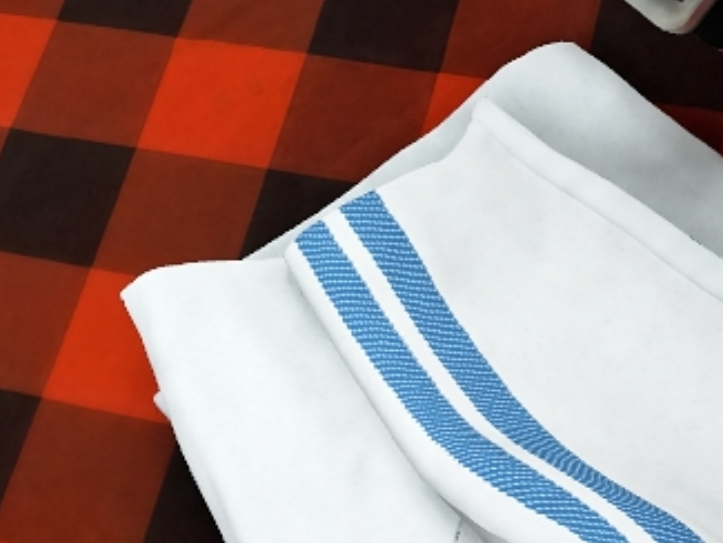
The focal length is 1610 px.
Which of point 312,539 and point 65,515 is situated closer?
point 312,539

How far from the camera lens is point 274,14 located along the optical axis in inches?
18.76

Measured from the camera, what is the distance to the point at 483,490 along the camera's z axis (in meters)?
0.346

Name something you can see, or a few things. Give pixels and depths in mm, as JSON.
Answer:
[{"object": "white cloth", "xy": [426, 381], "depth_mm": 366}]

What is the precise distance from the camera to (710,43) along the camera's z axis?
385 millimetres

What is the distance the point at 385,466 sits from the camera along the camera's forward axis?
1.181ft

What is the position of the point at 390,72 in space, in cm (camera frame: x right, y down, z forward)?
(0.8, -5.7, 46.0)

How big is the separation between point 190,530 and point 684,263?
0.136 m

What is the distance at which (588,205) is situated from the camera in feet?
1.283

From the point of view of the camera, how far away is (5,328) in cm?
43.5

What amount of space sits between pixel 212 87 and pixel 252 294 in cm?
10.4

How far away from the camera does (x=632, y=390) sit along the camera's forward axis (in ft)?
1.206

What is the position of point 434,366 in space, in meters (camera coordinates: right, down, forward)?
(0.017, 0.022, 0.370)

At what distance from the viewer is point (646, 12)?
359mm

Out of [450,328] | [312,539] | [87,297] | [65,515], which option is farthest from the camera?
[87,297]

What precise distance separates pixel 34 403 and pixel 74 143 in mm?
83

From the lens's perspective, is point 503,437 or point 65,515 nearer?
point 503,437

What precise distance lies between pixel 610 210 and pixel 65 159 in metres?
0.163
